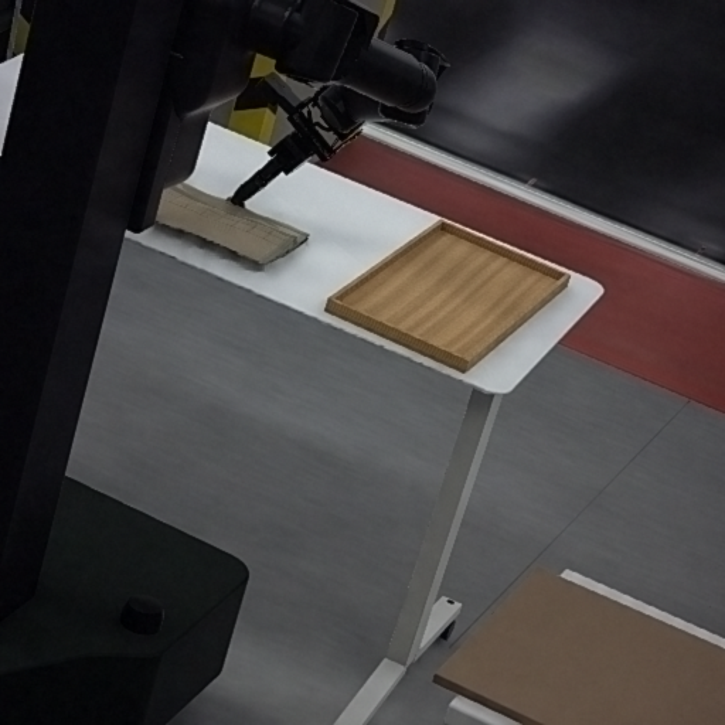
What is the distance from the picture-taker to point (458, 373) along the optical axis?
4465 mm

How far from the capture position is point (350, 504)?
5673mm

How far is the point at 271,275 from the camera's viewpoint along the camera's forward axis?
460.6 centimetres

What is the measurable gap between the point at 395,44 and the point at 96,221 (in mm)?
621

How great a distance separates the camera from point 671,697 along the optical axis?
14.293ft

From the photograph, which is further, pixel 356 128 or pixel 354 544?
pixel 354 544

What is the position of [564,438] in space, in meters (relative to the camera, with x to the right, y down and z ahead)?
(0.455, 0.171, 6.236)

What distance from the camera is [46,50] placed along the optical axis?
12.722 feet

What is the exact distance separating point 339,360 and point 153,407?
0.608 metres

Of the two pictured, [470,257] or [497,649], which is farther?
[470,257]

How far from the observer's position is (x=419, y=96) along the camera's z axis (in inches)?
167.15

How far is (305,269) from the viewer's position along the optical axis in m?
4.663

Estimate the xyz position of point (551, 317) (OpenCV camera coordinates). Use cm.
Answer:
(32.6, -7.7, 476.2)

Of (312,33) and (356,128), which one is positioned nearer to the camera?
(312,33)

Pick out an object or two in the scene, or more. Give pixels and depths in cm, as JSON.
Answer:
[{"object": "wooden tray", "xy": [496, 248], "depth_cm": 492.4}, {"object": "beige towel", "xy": [186, 215], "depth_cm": 466.8}]

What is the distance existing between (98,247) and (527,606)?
976 mm

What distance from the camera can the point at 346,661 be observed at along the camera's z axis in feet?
16.770

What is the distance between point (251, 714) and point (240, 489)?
32.45 inches
